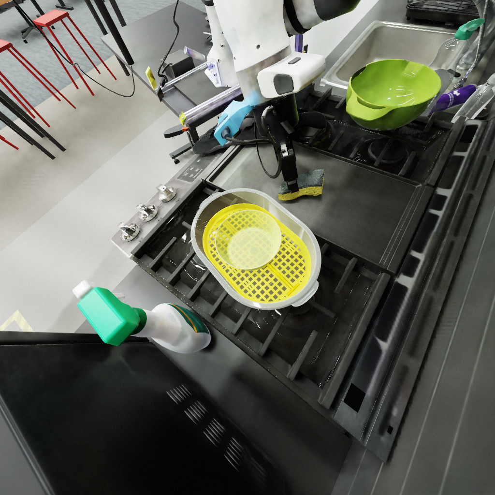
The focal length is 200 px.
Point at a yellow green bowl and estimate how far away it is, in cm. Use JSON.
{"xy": [245, 246], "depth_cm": 39.9}
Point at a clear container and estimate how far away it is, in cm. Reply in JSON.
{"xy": [226, 199], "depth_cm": 41.8}
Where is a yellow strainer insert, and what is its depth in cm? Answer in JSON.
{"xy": [222, 213], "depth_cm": 43.8}
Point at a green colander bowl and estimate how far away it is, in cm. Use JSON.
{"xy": [417, 81], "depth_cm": 48.6}
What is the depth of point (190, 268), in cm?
48.7
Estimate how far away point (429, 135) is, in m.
0.545
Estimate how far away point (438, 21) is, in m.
0.887
